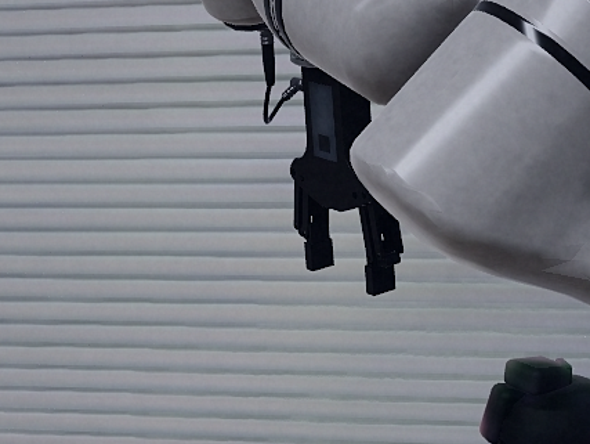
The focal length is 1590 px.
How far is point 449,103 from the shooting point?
57.1 cm

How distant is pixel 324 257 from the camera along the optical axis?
108.7 centimetres

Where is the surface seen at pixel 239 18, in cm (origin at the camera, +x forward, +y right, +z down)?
(80.2, -2.8, -10.3)

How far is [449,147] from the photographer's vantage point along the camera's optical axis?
566 millimetres

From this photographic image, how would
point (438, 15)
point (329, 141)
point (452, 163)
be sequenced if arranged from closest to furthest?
point (452, 163) → point (438, 15) → point (329, 141)

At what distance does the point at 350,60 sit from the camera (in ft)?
2.17

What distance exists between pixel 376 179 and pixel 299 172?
0.49 meters

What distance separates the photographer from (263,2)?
0.72 meters

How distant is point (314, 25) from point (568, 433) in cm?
48.9

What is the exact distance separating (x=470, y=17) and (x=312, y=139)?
0.45 m

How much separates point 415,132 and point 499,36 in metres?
0.05

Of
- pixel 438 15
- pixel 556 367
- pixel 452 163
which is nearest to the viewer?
pixel 452 163

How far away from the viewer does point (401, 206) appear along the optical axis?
57.4 centimetres

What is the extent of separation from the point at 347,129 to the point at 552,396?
243 mm

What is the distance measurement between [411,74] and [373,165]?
9.6cm

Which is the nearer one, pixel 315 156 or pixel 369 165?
pixel 369 165

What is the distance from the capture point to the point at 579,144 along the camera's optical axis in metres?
0.57

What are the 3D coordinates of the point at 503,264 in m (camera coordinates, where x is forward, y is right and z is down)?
(0.581, 0.076, 0.016)

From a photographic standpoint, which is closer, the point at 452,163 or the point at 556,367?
the point at 452,163

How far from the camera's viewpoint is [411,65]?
0.66 metres

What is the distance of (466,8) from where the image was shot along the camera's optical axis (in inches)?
24.93

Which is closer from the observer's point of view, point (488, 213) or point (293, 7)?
point (488, 213)

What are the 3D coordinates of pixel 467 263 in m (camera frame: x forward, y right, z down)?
(0.590, 0.064, 0.015)
